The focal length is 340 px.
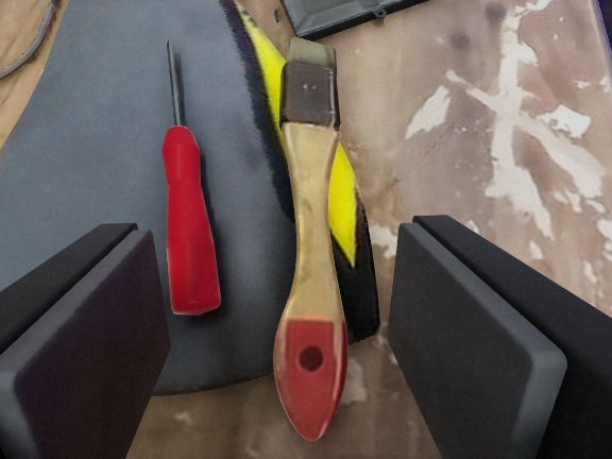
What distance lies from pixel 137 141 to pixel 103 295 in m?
0.126

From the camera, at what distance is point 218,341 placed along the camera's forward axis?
123mm

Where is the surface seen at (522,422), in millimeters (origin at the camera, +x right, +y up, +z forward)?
(21, -19, 34)

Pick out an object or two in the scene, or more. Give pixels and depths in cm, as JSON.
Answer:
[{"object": "paint brush", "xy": [315, 310], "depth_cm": 11.3}, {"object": "red handled screwdriver", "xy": [184, 238], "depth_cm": 11.5}]

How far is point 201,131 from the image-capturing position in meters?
0.144

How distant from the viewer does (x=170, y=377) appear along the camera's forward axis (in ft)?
0.387

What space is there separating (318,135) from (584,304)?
0.111 metres

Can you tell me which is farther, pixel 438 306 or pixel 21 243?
pixel 21 243

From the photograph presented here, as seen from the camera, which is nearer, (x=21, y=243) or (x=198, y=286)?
(x=198, y=286)

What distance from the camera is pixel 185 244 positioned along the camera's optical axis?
0.375 ft

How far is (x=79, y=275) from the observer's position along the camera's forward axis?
43 millimetres

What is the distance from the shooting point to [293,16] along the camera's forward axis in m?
0.184

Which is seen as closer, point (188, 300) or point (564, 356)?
point (564, 356)

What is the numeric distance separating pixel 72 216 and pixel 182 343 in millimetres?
75

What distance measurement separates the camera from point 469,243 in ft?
0.175

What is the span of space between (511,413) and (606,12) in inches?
15.41

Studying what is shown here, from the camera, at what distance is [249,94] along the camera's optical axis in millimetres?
148

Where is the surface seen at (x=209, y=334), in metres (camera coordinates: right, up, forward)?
(-0.035, -0.038, 0.124)
